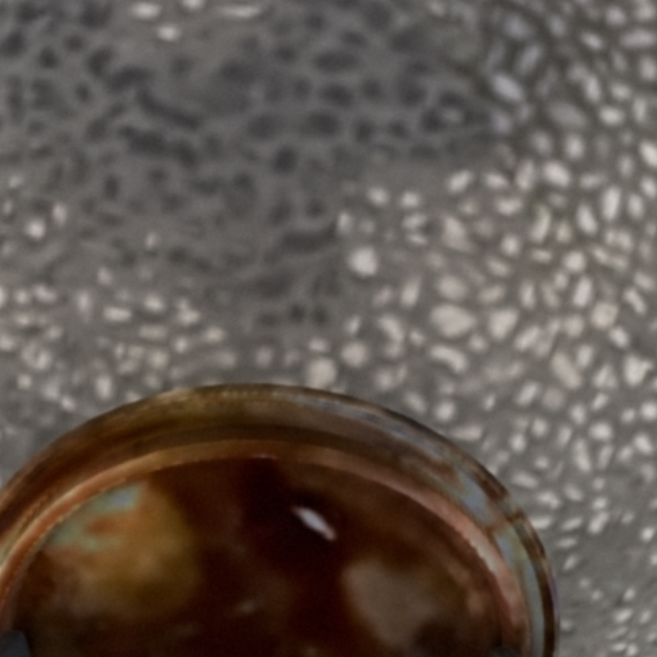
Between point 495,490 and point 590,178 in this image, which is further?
point 590,178

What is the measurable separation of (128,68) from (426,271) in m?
0.083

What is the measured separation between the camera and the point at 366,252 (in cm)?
15.3

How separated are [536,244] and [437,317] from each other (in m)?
0.030

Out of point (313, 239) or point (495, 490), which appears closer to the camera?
point (495, 490)

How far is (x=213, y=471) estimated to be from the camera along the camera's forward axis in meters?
0.094

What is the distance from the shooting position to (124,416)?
0.089m

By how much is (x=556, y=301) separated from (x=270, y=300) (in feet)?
0.225

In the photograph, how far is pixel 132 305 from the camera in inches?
6.00

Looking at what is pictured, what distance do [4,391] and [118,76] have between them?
3.24 inches

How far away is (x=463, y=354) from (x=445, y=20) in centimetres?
7.9

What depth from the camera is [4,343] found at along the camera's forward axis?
0.499 feet

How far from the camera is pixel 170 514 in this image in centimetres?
9.5

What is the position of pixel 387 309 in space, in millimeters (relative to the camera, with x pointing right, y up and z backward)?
(14, 4, -155)

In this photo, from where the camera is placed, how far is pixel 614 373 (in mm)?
161

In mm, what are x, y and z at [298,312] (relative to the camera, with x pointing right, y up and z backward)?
(-7, 4, -155)

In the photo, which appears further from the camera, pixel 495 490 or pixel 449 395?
pixel 449 395

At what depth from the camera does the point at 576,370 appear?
160 millimetres

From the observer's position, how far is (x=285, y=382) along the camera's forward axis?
0.517 feet

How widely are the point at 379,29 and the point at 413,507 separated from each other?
0.106 metres

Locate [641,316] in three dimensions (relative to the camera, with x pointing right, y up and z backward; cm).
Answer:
(7.9, 0.5, -15.8)
